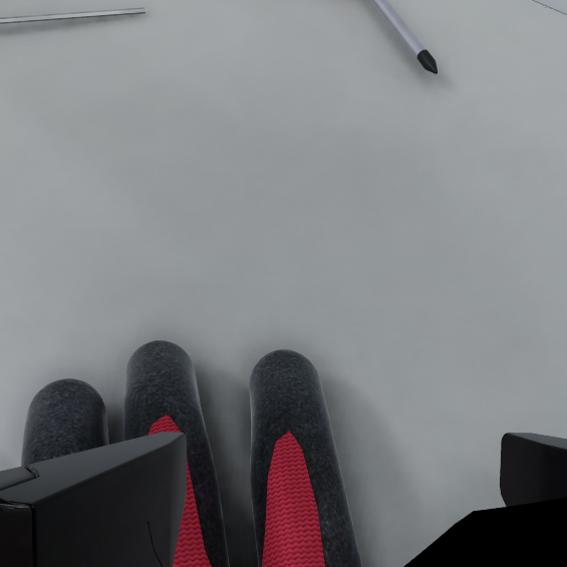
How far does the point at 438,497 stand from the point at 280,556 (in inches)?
2.40

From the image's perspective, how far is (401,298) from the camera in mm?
216

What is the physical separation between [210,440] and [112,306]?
2.42 inches

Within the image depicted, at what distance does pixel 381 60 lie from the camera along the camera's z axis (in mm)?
304

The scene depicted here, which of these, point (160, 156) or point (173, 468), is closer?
point (173, 468)

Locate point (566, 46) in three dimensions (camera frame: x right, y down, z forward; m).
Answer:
(0.144, -0.120, 0.314)

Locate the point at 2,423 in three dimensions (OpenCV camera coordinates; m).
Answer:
(-0.086, 0.043, 0.185)

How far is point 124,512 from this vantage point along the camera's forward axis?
66 mm

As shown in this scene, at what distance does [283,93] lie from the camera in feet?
0.940

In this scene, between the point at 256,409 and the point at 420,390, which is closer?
the point at 256,409

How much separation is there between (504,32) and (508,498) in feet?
0.950

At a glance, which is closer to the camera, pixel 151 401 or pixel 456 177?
pixel 151 401

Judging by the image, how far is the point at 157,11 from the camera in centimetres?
32.9

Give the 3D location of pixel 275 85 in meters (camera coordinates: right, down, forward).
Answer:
(-0.004, -0.094, 0.290)

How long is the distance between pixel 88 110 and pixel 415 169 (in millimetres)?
149

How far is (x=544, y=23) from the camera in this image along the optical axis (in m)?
0.327

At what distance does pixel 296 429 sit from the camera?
0.488 ft

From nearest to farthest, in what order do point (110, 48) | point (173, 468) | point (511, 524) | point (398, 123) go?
point (511, 524)
point (173, 468)
point (398, 123)
point (110, 48)

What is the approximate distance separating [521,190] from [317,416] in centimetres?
14.9

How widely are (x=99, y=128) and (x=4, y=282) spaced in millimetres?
88

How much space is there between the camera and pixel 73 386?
0.541ft

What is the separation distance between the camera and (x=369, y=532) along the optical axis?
0.551 ft

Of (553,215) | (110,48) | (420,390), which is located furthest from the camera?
(110,48)
